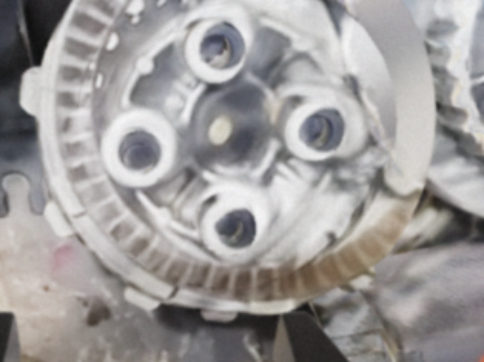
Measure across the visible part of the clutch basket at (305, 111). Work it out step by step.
Physical size ≈ 11.2 cm
Edges: (40, 156), (432, 74)
Size in the image = sqrt((432 - 40)^2 + (156 - 74)^2) = 400 px
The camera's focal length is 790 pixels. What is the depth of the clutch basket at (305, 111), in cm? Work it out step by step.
Depth = focal length * physical size / size in the image = 790 * 11.2 / 400 = 22.1 cm
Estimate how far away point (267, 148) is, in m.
0.246
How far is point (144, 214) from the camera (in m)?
0.242
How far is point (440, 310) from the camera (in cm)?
22.7
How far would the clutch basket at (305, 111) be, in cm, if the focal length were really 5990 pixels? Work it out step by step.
Depth = focal length * physical size / size in the image = 5990 * 11.2 / 400 = 167.7 cm
